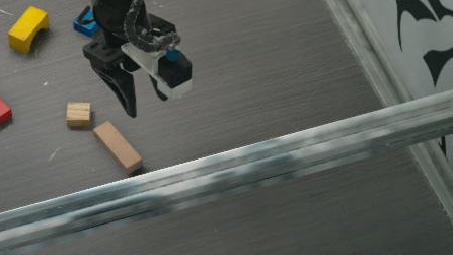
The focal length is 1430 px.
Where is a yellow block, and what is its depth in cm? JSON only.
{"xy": [34, 19], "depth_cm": 194.2}
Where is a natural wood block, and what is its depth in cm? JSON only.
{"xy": [130, 154], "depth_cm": 180.5}
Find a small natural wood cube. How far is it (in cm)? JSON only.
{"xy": [77, 110], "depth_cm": 185.5}
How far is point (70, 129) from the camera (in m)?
1.852
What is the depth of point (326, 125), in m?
1.338
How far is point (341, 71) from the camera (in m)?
1.906
